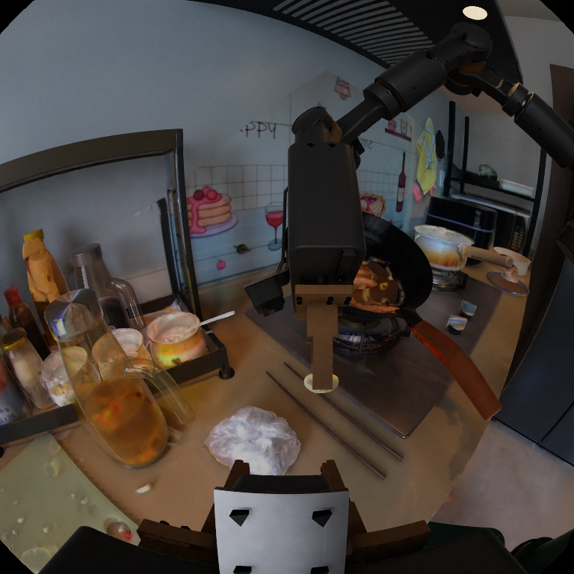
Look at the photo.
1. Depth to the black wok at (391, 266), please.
Around 55.8 cm.
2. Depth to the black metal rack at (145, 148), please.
Around 28.2 cm.
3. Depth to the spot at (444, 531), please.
Around 45.9 cm.
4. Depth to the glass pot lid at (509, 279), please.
Around 68.6 cm.
